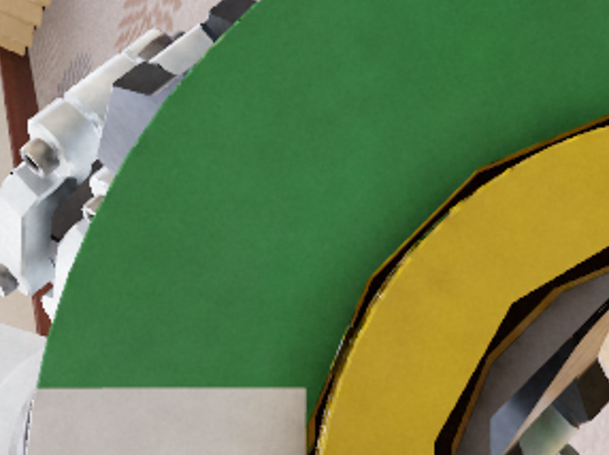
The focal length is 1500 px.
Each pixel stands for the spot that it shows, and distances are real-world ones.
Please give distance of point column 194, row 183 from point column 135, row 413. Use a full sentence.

The distance from point column 194, row 183 to point column 135, row 413 is 0.9 inches.

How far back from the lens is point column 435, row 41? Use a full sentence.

The camera is separated from point column 435, row 41 by 5.5 inches.

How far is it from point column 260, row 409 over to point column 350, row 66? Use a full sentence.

The Euclidean distance from point column 260, row 409 to point column 350, row 66 measures 1.3 inches.

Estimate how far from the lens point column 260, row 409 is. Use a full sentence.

The z-distance from the camera to point column 260, row 409 is 5.5 inches.

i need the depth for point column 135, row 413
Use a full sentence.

Point column 135, row 413 appears at a camera distance of 5.6 inches.

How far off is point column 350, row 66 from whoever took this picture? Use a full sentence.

Point column 350, row 66 lies at roughly 5.5 inches from the camera.

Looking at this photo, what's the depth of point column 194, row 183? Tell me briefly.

Point column 194, row 183 is at a depth of 5.6 inches.

